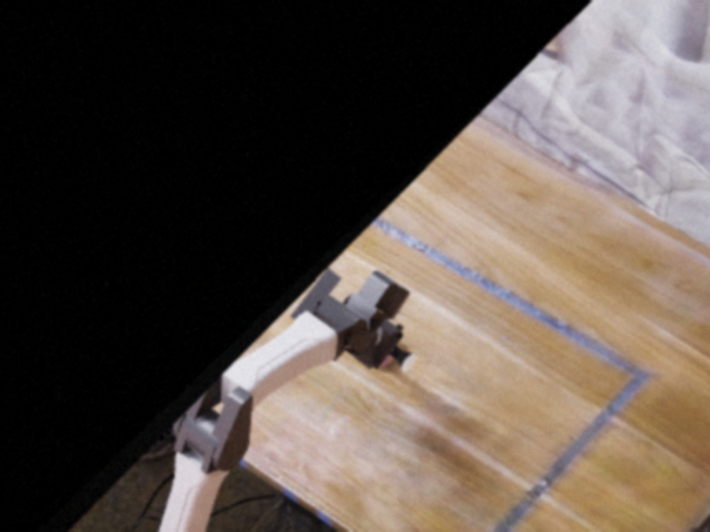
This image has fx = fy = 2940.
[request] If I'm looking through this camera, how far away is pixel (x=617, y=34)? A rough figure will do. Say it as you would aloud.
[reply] four hundred thirty-nine centimetres
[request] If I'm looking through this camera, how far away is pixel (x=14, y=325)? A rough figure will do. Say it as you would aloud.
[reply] two hundred sixty-six centimetres
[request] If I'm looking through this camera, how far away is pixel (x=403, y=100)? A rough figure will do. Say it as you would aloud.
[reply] two hundred seventy-eight centimetres
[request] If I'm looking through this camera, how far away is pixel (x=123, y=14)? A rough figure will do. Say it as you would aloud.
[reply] two hundred eighty-eight centimetres
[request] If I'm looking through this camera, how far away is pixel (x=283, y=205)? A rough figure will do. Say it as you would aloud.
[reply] two hundred seventy-two centimetres
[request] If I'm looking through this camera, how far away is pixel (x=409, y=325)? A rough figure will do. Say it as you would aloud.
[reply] four hundred sixty centimetres
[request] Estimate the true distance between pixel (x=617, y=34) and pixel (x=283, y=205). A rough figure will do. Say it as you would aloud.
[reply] one hundred seventy-six centimetres
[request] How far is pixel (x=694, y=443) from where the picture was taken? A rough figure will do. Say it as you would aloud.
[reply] four hundred forty-one centimetres
